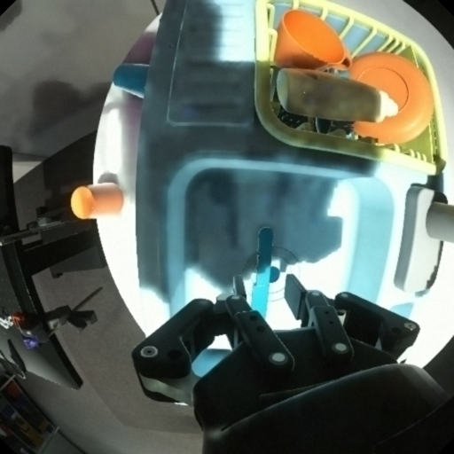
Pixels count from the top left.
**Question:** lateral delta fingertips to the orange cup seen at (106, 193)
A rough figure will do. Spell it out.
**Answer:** fifteen centimetres to the left

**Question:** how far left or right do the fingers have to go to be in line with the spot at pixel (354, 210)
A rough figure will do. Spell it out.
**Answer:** nine centimetres to the right

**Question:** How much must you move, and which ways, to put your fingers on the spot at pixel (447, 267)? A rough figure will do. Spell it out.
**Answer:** thirty-eight centimetres to the right, four centimetres down and six centimetres forward

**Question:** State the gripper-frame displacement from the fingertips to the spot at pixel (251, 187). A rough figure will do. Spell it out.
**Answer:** one centimetre to the left, eight centimetres up and three centimetres forward

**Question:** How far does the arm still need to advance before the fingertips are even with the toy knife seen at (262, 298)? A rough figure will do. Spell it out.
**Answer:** three centimetres

